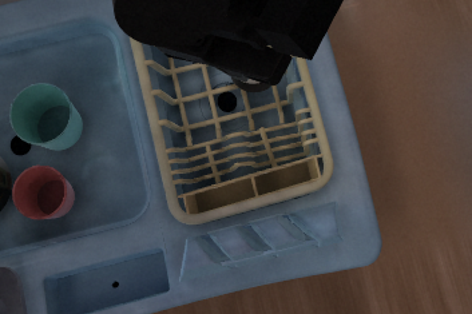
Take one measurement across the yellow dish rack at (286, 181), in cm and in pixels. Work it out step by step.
Physical span ≈ 13.0 cm
Edges: (152, 133), (315, 96)
Apparent span = √((315 - 152)² + (133 - 96)²) = 167 px
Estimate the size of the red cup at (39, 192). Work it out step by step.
Physical span ≈ 4.7 cm
Edges: (12, 192), (73, 192)
Apparent span = 73 - 12 = 61 px
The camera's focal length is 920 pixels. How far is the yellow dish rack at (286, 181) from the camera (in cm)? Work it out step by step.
Distance = focal length · physical span / apparent span = 920 · 13.0 / 167 = 71.6 cm
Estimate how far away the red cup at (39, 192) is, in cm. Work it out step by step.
Distance = focal length · physical span / apparent span = 920 · 4.7 / 61 = 70.9 cm
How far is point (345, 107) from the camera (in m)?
0.731
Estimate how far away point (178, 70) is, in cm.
78.6
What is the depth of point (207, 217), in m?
0.702
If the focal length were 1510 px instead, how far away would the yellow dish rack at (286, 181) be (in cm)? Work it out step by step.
Distance = focal length · physical span / apparent span = 1510 · 13.0 / 167 = 117.5 cm
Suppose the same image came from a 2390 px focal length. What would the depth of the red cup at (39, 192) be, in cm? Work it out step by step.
Distance = focal length · physical span / apparent span = 2390 · 4.7 / 61 = 184.1 cm
